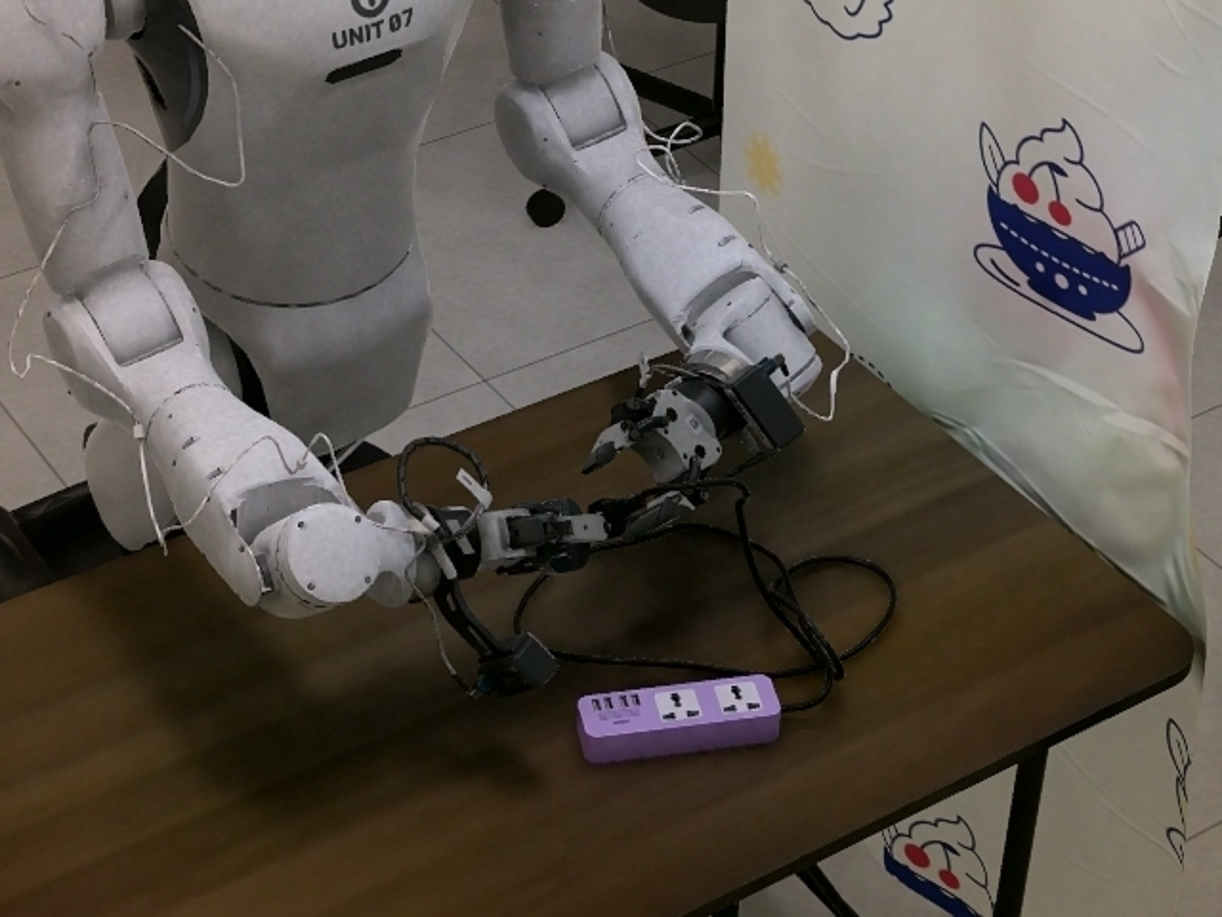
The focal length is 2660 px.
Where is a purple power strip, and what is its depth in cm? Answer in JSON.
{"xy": [629, 721], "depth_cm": 211.4}
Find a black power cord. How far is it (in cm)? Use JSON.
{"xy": [818, 652], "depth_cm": 217.8}
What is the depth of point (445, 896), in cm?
200.6
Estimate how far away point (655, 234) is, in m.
2.352
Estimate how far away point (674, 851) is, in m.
2.048
